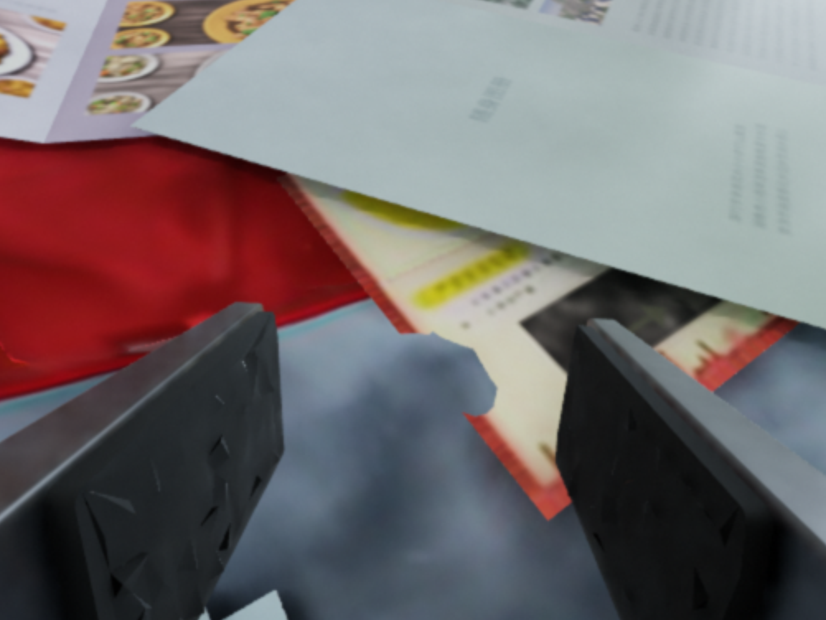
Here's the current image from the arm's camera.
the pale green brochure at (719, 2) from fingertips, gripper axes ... 128 mm right, 98 mm up, 185 mm forward
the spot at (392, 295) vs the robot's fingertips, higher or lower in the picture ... higher
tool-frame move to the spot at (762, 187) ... 100 mm right, 26 mm up, 84 mm forward
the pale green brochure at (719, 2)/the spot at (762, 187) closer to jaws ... spot at (762, 187)
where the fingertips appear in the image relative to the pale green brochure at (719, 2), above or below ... below
